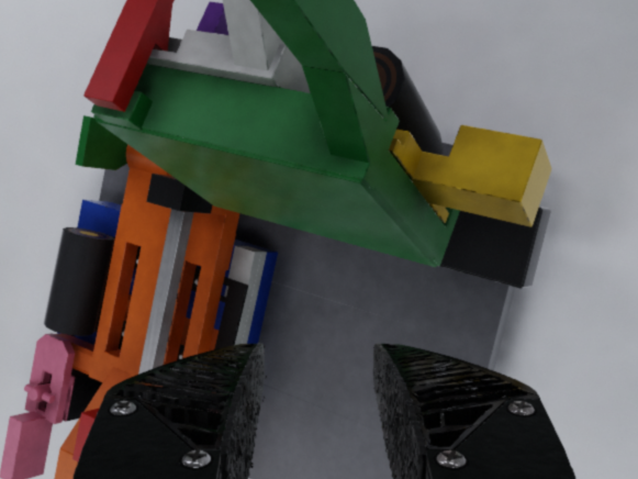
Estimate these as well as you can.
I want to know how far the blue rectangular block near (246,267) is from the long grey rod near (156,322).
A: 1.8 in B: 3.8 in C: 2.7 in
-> A
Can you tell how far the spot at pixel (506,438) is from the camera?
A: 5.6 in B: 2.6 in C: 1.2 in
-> A
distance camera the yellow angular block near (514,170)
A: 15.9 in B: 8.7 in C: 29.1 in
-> B
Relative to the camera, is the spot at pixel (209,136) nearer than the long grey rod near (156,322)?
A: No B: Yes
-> B
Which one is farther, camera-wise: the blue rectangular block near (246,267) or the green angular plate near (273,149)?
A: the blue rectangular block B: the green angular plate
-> A
